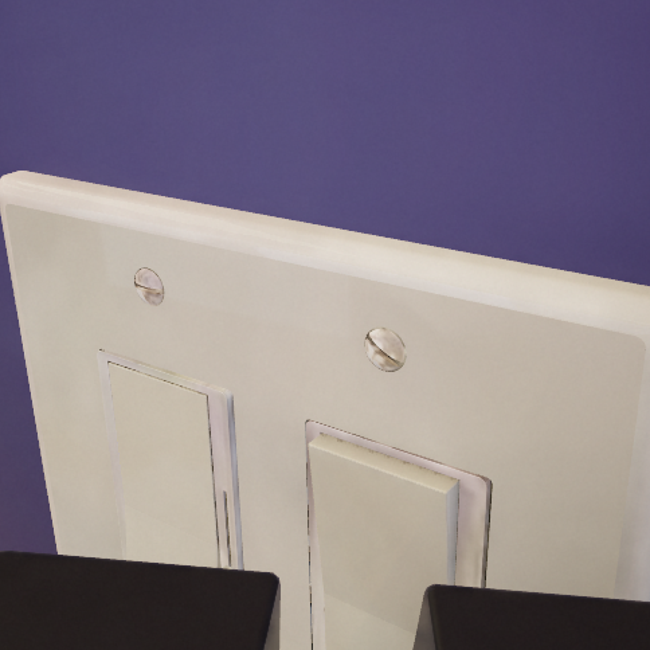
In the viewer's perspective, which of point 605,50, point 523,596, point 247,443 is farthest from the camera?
point 247,443

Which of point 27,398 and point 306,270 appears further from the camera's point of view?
point 27,398

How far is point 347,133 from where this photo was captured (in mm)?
126

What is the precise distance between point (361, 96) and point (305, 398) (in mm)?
47

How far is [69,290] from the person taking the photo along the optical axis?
16.4 centimetres

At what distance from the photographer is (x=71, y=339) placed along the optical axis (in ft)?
0.56

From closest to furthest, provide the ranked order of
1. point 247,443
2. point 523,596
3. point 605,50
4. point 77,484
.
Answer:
point 523,596 → point 605,50 → point 247,443 → point 77,484

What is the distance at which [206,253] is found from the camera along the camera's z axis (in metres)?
0.14

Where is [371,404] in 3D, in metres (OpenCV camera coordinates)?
(0.007, 0.012, 0.133)

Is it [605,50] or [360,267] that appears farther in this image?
[360,267]

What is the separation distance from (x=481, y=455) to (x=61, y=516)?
106 millimetres

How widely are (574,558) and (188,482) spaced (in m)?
0.07

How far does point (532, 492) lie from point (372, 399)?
0.086ft

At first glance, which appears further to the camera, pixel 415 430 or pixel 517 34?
pixel 415 430

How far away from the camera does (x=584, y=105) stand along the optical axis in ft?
0.35

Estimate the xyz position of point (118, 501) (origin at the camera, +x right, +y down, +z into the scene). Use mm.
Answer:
(-41, 35, 178)

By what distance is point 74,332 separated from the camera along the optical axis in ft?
0.55

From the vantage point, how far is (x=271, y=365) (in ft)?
0.47

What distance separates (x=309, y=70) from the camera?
0.13 metres

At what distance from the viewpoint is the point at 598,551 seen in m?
0.12

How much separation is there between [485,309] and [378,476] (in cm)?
3.2

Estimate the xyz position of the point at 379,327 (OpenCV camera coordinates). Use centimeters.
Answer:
(0.8, 0.0, 12.7)
